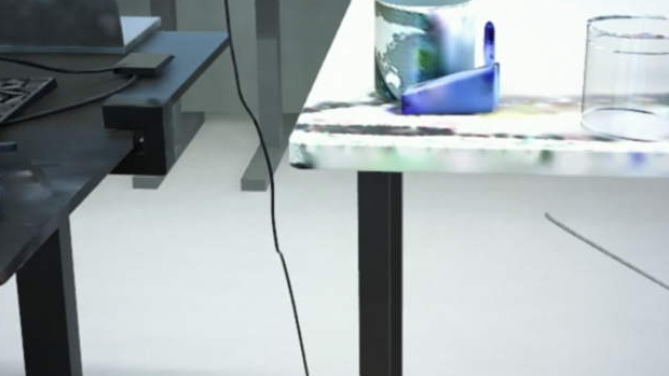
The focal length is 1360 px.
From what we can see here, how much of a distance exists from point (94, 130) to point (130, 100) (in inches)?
2.20

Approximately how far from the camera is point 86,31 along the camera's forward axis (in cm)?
199.4

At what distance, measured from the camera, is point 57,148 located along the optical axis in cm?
157.3

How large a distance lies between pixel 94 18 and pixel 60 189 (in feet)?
1.98

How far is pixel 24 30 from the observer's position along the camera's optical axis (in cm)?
200.6

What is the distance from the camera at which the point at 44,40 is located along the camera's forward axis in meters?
2.01

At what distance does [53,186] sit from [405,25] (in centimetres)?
40.8

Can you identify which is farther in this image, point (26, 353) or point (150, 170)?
point (26, 353)

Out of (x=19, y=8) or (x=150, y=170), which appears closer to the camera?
(x=150, y=170)

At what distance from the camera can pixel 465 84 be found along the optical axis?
139.1cm

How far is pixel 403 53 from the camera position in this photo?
4.686 ft

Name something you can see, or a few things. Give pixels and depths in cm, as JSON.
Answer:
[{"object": "blue stand", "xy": [458, 98], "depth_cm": 139.6}, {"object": "tub", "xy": [440, 16], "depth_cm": 141.0}, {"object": "clear container", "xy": [650, 72], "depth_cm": 129.5}]

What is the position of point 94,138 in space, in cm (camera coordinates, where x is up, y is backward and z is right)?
(5.9, -160.8, -28.3)

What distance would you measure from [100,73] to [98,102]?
15.6 centimetres

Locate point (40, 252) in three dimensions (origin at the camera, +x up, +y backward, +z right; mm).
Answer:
(-104, -2185, -471)

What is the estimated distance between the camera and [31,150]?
1.57 meters

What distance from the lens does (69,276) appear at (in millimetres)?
2228

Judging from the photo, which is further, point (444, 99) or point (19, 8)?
point (19, 8)
